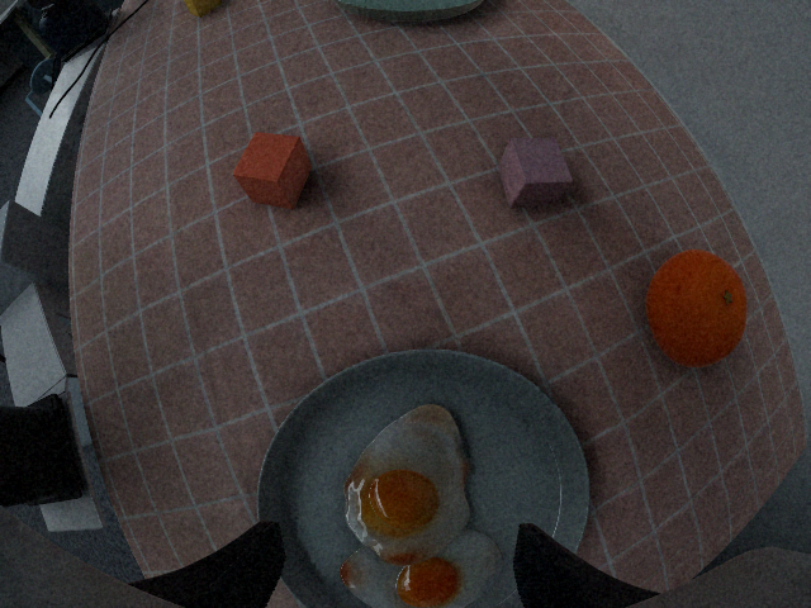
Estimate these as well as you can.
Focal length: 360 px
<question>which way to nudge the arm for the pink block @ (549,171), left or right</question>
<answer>right</answer>
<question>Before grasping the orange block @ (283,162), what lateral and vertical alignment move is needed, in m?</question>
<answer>left: 0.068 m / up: 0.169 m</answer>
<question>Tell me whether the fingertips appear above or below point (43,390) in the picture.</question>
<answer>below</answer>
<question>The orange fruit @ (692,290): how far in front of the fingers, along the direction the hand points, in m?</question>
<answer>0.055 m</answer>
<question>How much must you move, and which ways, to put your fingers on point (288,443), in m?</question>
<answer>left: 0.061 m / up: 0.011 m / forward: 0.070 m</answer>
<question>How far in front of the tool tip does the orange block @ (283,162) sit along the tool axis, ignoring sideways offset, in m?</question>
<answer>0.089 m</answer>
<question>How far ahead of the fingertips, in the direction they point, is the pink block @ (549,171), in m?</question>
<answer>0.090 m</answer>
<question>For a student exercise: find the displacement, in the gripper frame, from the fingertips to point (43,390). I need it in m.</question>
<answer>left: 0.302 m / up: 0.014 m / forward: 0.076 m</answer>
